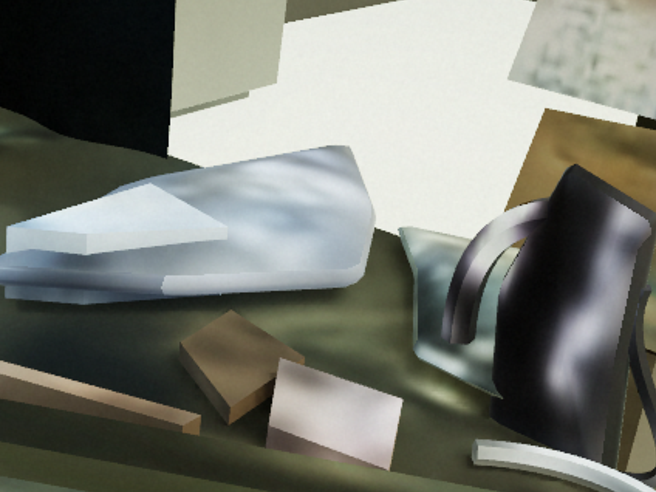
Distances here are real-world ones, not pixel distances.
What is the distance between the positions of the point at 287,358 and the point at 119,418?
68 mm

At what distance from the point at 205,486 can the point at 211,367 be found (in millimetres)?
66

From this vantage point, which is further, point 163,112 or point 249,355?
point 163,112

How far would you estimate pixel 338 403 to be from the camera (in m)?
0.324

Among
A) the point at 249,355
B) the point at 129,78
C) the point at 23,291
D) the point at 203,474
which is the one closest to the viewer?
the point at 203,474

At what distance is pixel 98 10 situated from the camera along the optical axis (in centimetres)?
50.8

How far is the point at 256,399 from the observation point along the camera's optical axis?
338mm

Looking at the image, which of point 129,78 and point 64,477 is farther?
point 129,78

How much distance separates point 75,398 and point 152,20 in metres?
0.238

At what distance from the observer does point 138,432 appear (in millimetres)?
297

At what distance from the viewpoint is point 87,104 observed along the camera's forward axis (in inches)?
20.75

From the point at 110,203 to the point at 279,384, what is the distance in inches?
4.21

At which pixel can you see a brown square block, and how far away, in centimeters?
(218, 367), 34.6 centimeters

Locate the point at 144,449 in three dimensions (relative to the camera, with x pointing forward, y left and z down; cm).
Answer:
(29.0, 4.5, 5.0)

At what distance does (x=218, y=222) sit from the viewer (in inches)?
15.68

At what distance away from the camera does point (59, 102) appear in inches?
21.01

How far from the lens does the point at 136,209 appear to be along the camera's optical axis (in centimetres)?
39.9

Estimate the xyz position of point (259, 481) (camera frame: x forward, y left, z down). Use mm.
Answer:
(284, 16, 56)
